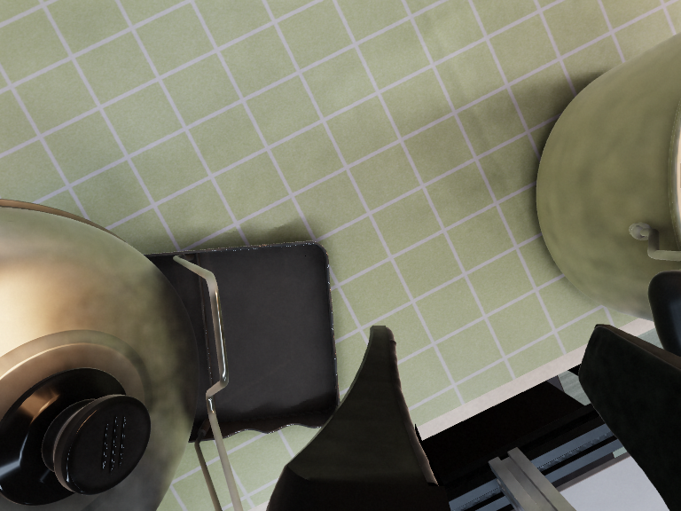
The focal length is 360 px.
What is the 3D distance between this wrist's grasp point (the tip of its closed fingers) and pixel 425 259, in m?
0.173

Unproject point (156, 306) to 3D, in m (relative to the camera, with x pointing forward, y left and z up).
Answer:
(0.211, 0.107, -0.030)

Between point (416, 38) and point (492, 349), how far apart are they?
0.830ft

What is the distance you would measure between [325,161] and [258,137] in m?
0.054

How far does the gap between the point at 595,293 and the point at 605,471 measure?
0.615 ft

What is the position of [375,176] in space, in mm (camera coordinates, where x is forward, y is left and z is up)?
(281, -27, 61)

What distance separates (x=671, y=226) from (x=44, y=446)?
11.68 inches

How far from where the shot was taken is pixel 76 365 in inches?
6.45

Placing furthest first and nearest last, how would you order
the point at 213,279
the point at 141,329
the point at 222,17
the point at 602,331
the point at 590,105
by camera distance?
the point at 222,17
the point at 590,105
the point at 141,329
the point at 213,279
the point at 602,331

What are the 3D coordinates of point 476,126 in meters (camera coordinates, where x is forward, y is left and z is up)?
(0.284, -0.107, 0.101)

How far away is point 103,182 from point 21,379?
0.547 feet

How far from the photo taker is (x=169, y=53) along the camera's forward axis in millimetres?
264

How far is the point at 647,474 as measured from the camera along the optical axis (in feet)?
0.306

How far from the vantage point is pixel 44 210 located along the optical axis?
194 mm

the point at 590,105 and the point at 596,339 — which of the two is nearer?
the point at 596,339

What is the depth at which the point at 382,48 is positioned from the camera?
0.900 feet

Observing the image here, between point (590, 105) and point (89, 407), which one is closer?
point (89, 407)

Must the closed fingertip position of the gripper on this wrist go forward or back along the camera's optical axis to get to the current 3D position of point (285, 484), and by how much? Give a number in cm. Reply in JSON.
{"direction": "back", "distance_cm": 6.9}

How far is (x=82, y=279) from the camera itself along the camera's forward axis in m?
0.173

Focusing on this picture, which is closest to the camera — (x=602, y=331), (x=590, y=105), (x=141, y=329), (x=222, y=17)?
(x=602, y=331)

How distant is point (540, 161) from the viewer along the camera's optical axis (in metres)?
0.280

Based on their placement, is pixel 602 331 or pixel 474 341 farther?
pixel 474 341

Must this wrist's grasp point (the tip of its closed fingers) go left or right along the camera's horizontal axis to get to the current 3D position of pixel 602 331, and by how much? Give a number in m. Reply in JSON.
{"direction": "right", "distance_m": 0.032}

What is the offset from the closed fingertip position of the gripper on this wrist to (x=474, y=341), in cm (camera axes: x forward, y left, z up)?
(17.7, -6.3, -4.0)

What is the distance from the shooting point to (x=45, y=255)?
0.534ft

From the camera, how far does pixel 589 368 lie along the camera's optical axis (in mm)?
114

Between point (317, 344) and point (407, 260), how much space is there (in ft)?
0.319
